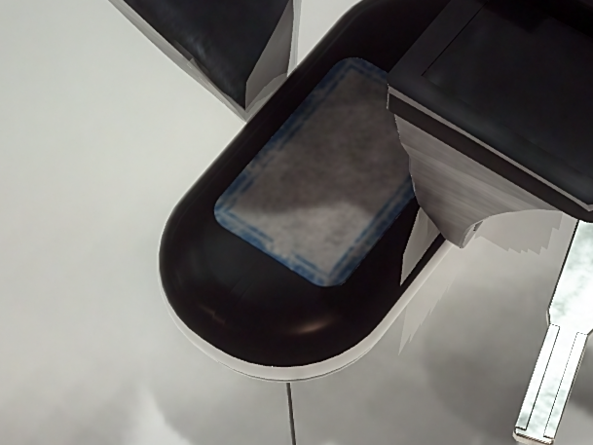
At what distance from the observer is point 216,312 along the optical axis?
0.251 metres

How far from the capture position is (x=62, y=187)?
1.095ft

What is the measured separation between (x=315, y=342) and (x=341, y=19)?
56mm

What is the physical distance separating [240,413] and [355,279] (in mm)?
64

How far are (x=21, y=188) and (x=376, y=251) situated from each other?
0.103 m

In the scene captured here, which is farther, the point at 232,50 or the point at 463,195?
the point at 232,50

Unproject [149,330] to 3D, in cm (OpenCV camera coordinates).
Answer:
(-2.6, 1.9, 31.7)

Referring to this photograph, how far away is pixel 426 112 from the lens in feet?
0.605

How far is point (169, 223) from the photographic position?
0.260 m

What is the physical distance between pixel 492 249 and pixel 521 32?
5.38 inches

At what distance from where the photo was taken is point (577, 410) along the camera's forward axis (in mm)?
304

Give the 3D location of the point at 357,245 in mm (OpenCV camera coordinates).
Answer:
(9, 3, 253)

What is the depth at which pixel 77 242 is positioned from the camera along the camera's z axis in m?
0.327

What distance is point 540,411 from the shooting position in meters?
0.250

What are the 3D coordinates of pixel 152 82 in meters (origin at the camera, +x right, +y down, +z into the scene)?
(-0.028, -0.027, 0.345)

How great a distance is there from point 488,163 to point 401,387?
12.9 centimetres

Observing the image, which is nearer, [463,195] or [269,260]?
[463,195]

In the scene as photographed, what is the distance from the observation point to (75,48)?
35.1cm

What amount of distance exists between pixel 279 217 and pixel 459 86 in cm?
7.6

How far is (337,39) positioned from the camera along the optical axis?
27.3cm
